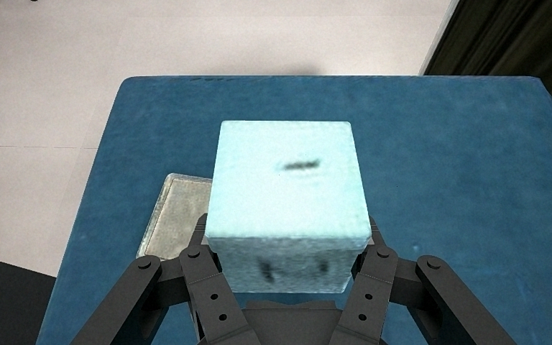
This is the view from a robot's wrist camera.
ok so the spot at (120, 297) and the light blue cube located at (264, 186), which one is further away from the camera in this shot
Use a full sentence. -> When the spot at (120, 297) and the light blue cube located at (264, 186) are compared by camera distance, the farther is the light blue cube located at (264, 186).
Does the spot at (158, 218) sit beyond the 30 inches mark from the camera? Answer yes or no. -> no
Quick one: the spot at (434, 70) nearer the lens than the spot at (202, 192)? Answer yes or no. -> no
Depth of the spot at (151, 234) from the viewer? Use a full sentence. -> Seen from the camera, the spot at (151, 234) lies at a depth of 13 inches.
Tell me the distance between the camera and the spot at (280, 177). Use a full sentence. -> The picture puts the spot at (280, 177) at a depth of 6 inches.
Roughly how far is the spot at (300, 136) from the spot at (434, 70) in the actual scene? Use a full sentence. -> Measured in 3D, the distance from the spot at (300, 136) to the spot at (434, 70) is 42 inches.
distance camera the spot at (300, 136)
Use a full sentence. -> From where the picture was taken, the spot at (300, 136) is about 6 inches away.
